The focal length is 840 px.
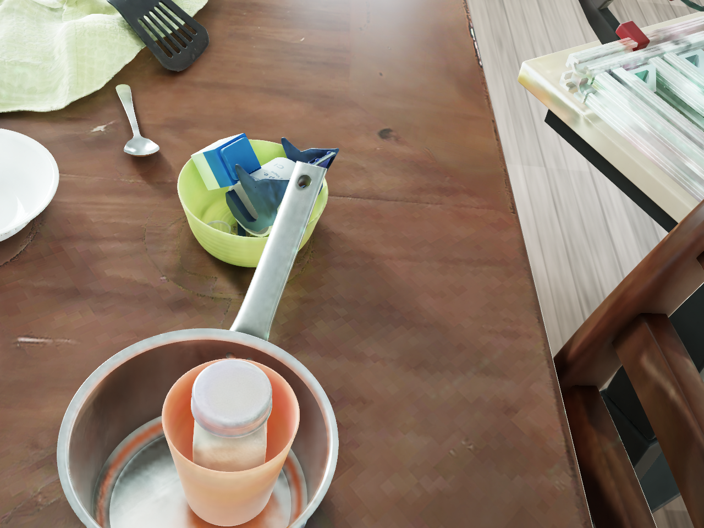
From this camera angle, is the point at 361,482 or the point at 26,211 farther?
the point at 26,211

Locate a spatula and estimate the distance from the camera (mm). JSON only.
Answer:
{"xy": [130, 11], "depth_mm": 831}

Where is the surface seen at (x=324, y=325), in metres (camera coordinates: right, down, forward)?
(-0.021, 0.047, 0.643)

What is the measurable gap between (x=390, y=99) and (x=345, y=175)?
137 mm

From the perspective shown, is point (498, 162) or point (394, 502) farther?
point (498, 162)

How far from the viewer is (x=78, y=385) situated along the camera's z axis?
578mm

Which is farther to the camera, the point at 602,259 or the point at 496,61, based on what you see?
the point at 496,61

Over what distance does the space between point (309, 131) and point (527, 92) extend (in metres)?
1.58

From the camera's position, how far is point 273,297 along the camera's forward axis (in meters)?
0.55

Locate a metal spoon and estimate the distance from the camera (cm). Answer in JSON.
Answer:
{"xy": [146, 148], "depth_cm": 75.7}

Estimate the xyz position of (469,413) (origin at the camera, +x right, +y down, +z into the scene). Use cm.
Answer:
(8.5, 10.8, 60.3)

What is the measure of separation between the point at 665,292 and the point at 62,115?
1.795ft

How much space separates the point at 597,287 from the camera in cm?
178.6

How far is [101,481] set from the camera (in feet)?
1.71

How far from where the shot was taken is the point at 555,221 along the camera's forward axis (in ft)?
6.28

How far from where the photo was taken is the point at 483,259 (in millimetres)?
716

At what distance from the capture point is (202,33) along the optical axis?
889mm

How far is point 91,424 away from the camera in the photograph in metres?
0.49

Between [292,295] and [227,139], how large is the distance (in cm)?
13.6
